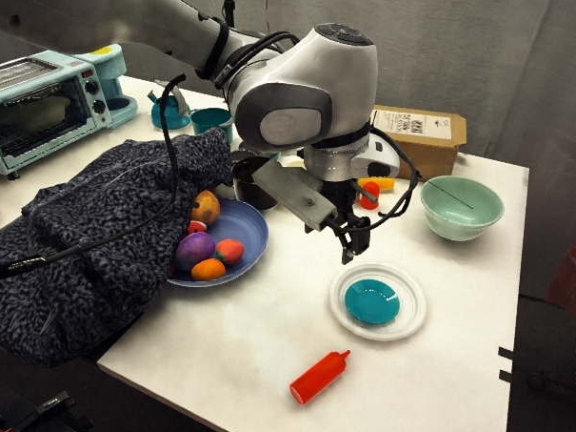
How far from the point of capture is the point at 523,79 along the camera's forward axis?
1.143 meters

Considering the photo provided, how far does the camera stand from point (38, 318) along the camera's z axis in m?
0.657

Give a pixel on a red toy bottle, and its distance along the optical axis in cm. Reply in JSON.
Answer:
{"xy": [317, 376], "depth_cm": 57.4}

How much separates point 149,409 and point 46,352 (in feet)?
2.828

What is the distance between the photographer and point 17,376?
144.7cm

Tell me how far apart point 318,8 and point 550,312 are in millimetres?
1498

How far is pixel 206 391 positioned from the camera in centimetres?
59.8

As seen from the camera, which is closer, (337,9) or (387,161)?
(387,161)

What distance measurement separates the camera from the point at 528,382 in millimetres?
1325

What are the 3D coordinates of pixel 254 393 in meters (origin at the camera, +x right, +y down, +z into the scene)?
(-0.049, 0.267, 0.593)

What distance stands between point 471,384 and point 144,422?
112.1 cm

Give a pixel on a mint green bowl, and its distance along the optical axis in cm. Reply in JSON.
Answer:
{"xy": [449, 214], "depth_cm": 87.6}

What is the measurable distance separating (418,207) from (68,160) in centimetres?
92.5

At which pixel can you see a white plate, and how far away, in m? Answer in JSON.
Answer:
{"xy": [417, 309], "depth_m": 0.685}

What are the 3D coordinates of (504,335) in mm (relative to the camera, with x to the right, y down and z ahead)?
(371, 205, 655)

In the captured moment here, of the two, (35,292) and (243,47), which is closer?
(243,47)

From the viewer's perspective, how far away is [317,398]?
58.5 cm

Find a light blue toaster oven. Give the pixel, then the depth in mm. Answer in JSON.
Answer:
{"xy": [24, 135], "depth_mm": 996}

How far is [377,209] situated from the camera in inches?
36.04

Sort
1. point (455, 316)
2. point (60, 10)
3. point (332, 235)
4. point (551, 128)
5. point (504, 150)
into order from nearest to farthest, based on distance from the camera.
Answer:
point (60, 10), point (455, 316), point (332, 235), point (551, 128), point (504, 150)

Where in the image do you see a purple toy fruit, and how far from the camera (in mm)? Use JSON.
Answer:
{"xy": [198, 245], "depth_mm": 738}

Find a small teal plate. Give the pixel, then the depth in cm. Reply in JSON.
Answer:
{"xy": [377, 309], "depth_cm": 69.6}

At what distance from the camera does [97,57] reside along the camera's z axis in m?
1.094
